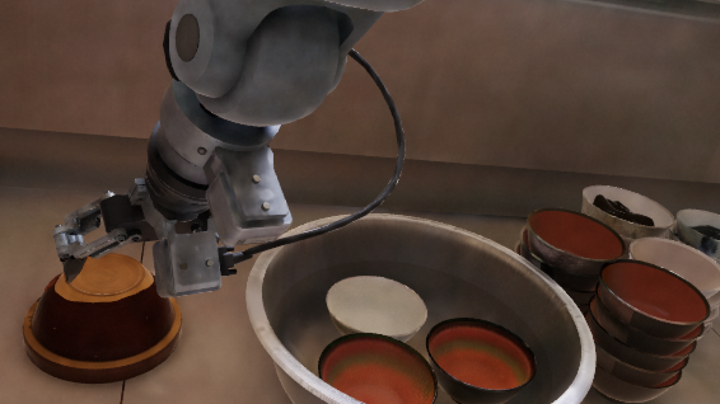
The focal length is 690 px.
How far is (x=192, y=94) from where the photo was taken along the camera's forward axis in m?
0.436

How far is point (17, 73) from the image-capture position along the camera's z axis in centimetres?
89.4

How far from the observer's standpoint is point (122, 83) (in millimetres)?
926

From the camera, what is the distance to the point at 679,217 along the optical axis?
3.364 feet

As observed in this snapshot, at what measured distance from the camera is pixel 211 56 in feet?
1.207

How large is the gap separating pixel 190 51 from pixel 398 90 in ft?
2.131

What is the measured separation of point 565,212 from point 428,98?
0.875 ft

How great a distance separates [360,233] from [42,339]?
1.230ft

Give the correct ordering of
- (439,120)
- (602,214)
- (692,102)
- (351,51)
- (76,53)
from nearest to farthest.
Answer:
(351,51)
(76,53)
(602,214)
(439,120)
(692,102)

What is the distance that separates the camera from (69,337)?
2.290 feet

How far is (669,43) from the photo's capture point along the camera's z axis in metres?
1.049

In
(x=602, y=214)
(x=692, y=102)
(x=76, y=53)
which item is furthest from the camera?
(x=692, y=102)

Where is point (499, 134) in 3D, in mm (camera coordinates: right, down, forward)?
(219, -107, 1073)

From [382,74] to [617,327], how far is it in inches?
18.56

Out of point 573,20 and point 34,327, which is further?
point 573,20

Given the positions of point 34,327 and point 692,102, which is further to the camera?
point 692,102

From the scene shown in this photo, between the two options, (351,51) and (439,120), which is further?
(439,120)

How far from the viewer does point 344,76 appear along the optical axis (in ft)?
3.210

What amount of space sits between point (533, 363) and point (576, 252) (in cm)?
20.1

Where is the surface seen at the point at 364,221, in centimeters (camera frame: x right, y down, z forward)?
(0.6, 2.5, 86.5)

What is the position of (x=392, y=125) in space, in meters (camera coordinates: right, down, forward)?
(0.049, -0.116, 1.031)

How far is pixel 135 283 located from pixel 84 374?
0.332ft

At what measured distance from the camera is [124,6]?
87.8 cm
